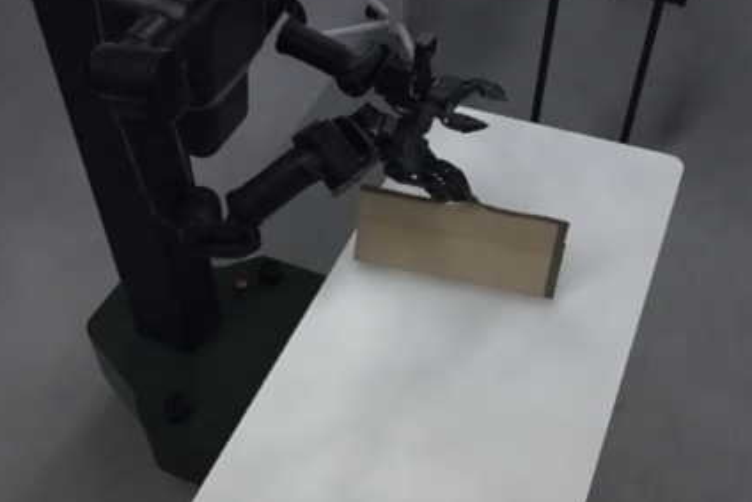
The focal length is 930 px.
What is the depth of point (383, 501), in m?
1.52
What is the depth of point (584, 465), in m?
1.55
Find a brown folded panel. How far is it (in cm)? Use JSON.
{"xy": [419, 235], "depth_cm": 181.2}
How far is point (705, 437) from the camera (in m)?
2.49
